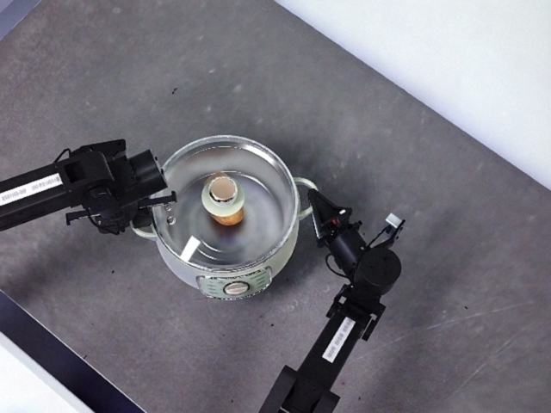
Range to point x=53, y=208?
Approximately 1.16 m
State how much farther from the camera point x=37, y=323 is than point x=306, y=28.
Approximately 0.55 m
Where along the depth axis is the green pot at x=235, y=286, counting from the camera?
Approximately 1.40 m
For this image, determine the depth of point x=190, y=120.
Approximately 1.65 m
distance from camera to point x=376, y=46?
Approximately 1.63 m
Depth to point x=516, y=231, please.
Approximately 1.58 m
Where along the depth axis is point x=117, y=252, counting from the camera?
Approximately 1.56 m
